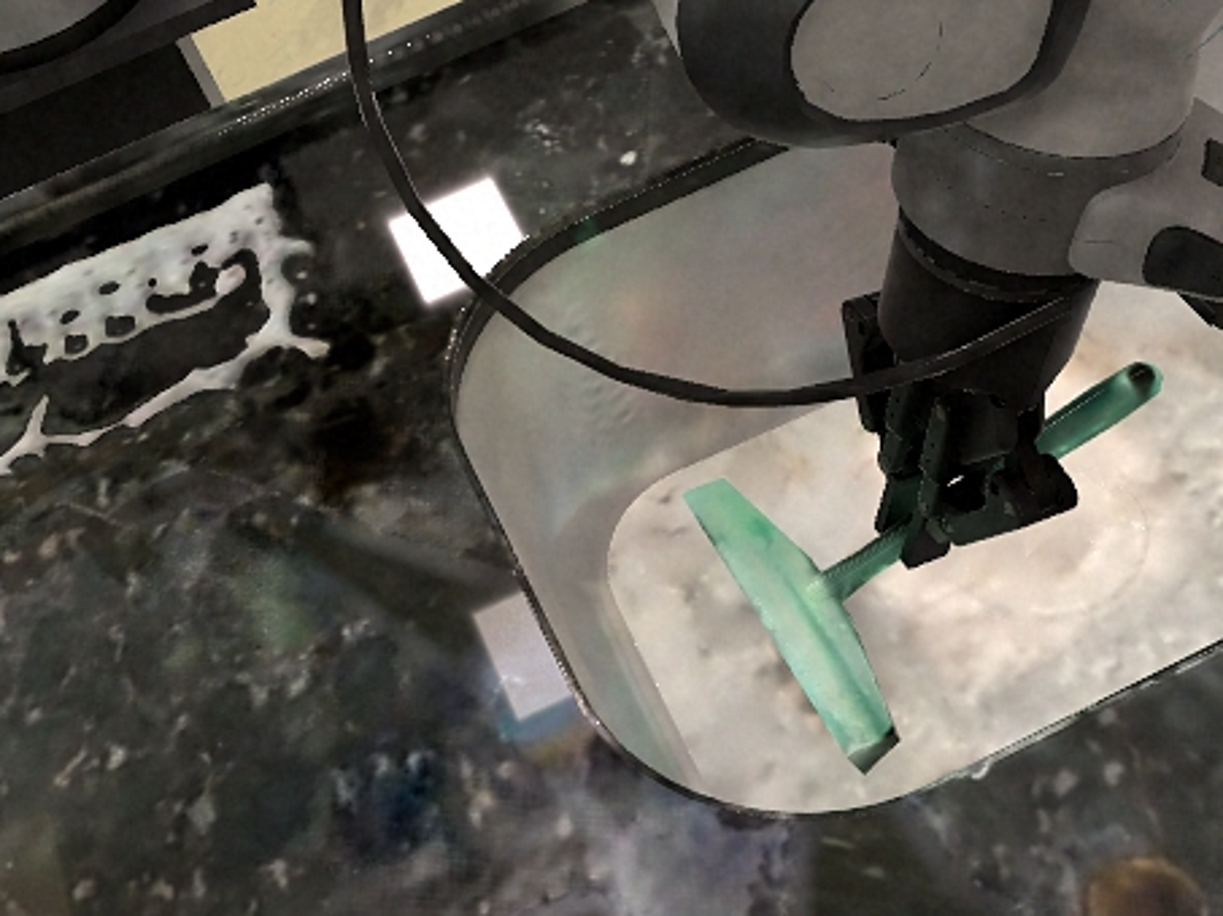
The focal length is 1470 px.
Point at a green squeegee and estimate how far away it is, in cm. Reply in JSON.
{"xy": [835, 682], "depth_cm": 62.5}
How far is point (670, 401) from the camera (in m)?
0.728
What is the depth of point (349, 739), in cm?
51.1
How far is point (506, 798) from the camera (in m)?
0.491
